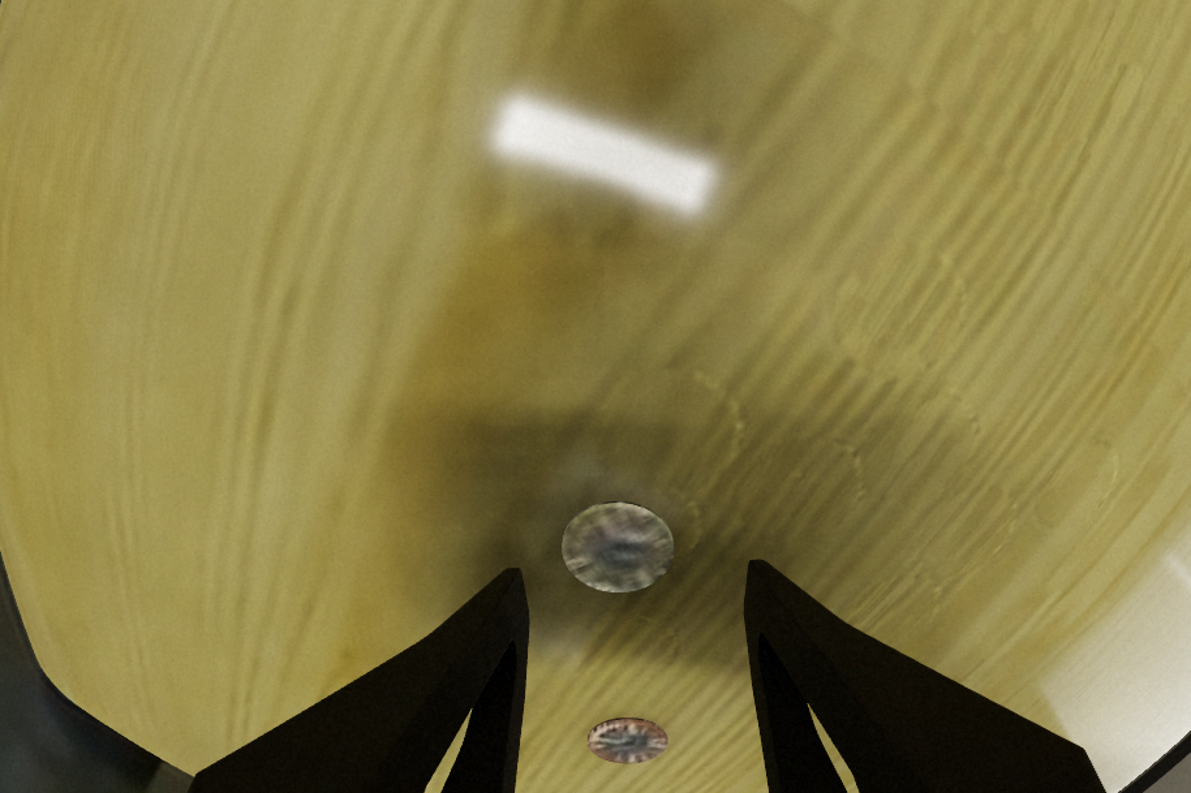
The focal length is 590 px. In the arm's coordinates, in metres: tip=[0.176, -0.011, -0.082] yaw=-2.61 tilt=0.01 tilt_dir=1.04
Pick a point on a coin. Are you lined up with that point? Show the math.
Coin: at (627, 745)
Where the gripper would land: (635, 539)
Gap right in the image: about -0.005 m
Gap up in the image: about -0.083 m
Image right, in the arm's axes = (cos(yaw), sin(yaw)) = (cos(-2.61), sin(-2.61)) = (-0.862, -0.507)
Image up, in the arm's axes = (-sin(yaw), cos(yaw)) = (0.507, -0.862)
Move = gap right * image right + gap up * image up = -0.005 * (-0.862, -0.507) + (-0.083) * (0.507, -0.862) = (-0.038, 0.074) m
Target = tip + move = (0.176, -0.011) + (-0.038, 0.074) = (0.138, 0.063) m
Distance to move = sqrt((-0.038)^2 + 0.074^2) = 0.083 m
Lined up (within 0.02 m)? 0.083 >= 0.02, so no
